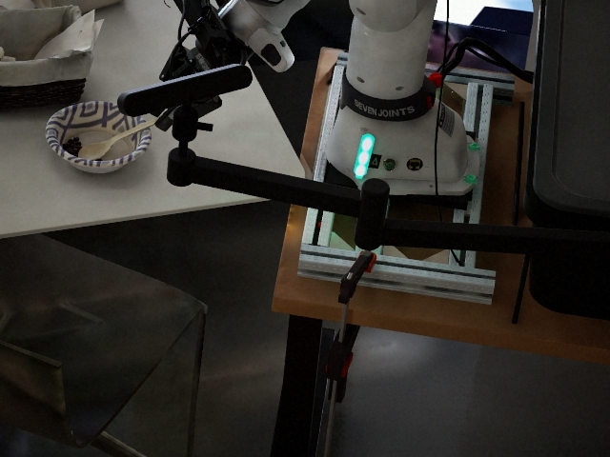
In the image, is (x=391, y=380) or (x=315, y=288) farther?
(x=391, y=380)

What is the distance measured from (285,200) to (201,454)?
108.4cm

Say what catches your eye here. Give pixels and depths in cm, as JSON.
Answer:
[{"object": "spoon", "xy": [100, 150], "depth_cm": 348.8}, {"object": "white napkins", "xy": [85, 39], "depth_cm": 354.3}]

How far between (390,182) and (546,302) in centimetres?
29.1

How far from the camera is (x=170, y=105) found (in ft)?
9.831

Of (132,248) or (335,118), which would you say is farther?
(132,248)

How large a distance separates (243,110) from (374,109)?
11.44 inches

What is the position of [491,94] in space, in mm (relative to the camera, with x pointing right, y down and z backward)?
(282, -203, -3660)

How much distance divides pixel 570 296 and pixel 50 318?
0.818 m

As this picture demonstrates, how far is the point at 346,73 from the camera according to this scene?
3411 millimetres

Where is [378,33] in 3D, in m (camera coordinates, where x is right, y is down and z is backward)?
(0.102, -0.269, -3.336)

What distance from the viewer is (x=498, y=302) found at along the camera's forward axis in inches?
131.73

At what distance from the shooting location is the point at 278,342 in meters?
4.295

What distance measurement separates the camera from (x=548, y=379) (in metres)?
4.280

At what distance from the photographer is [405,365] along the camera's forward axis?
168.40 inches

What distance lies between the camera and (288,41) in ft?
14.073

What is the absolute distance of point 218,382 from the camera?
13.792ft

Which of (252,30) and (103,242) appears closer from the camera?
(252,30)
